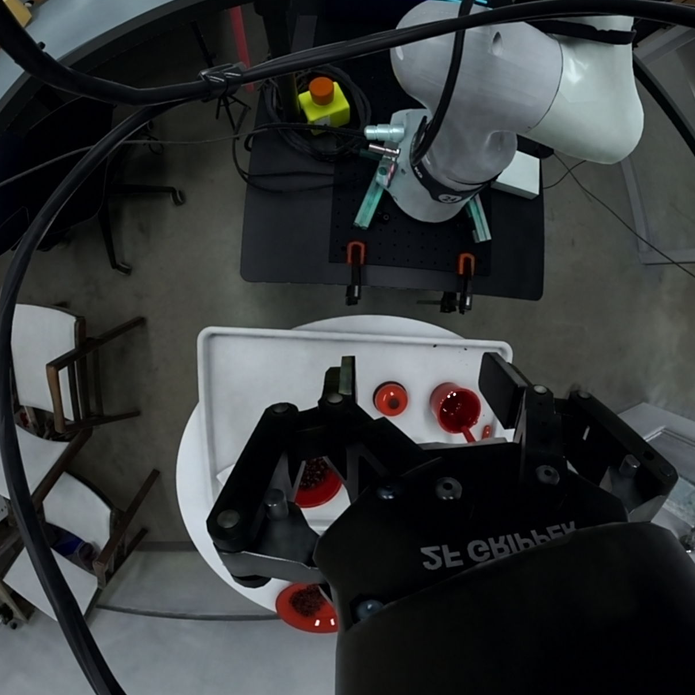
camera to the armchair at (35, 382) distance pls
About 0.970 metres.
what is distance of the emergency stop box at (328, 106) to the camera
About 0.476 metres.
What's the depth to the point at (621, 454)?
About 0.083 metres.
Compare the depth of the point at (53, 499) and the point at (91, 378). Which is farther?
The point at (91, 378).
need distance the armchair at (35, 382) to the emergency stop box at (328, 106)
About 1.425 metres.
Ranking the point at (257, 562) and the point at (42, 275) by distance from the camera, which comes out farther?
The point at (42, 275).
